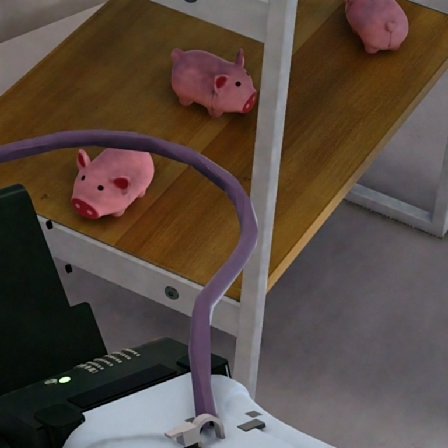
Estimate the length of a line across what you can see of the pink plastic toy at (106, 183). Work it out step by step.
Actual span ≈ 3.8 cm
Endpoints: (75, 180), (146, 188)
Span in the image = √((146 − 75)² + (188 − 180)²) = 71 px
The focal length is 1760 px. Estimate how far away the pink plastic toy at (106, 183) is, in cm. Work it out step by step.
Distance = focal length × actual span ÷ span in the image = 1760 × 3.8 ÷ 71 = 94.2 cm
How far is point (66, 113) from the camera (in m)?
0.965
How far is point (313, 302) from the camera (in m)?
1.106
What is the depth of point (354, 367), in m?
1.066
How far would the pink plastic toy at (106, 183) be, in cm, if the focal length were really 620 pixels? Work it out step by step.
Distance = focal length × actual span ÷ span in the image = 620 × 3.8 ÷ 71 = 33.2 cm
